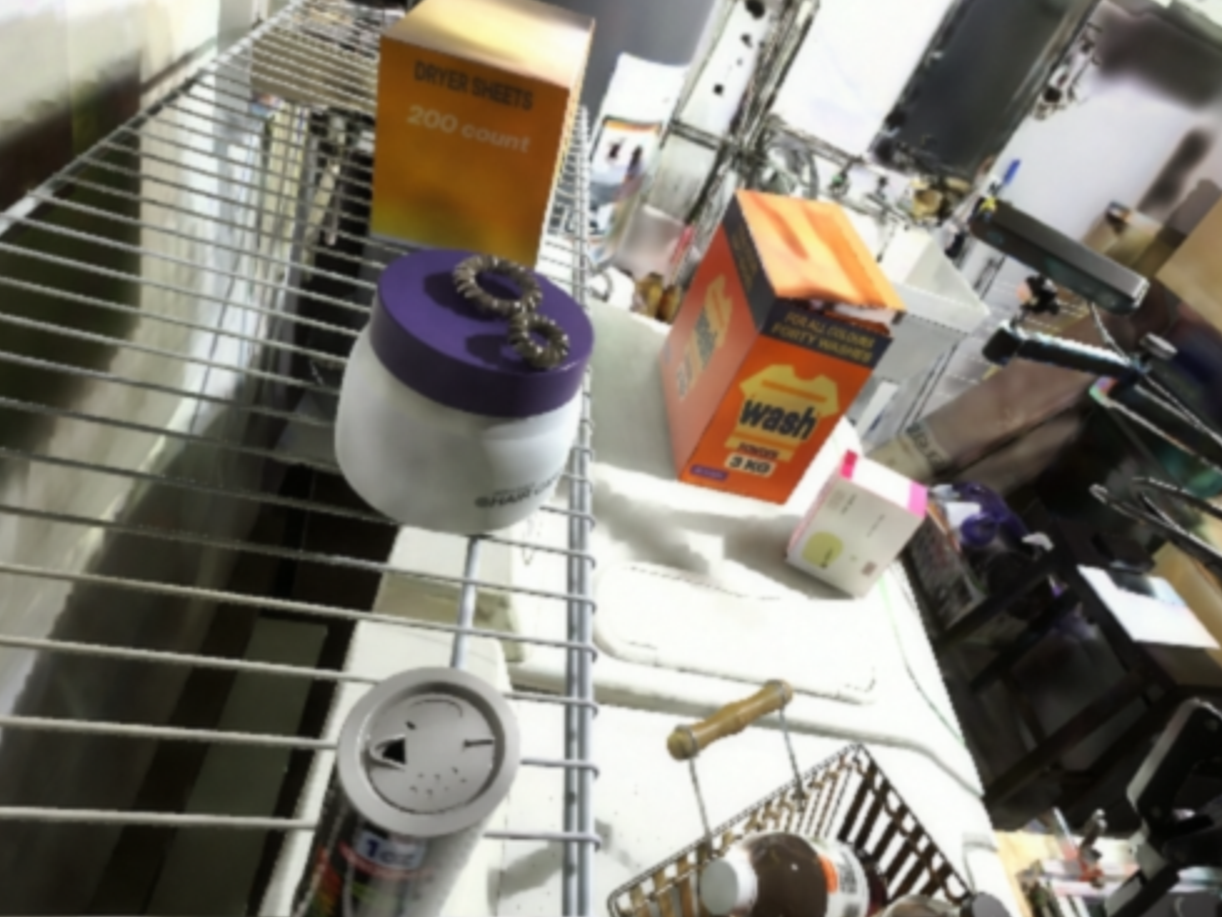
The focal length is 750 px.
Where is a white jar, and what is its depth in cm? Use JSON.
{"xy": [486, 490], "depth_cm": 31.1}
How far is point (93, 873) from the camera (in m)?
0.994
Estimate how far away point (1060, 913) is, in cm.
81.9
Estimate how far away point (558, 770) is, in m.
0.594
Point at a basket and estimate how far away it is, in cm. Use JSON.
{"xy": [700, 733], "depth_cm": 50.4}
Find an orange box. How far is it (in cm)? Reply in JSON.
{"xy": [735, 356], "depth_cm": 84.1}
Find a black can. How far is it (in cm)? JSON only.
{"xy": [388, 788], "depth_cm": 16.1}
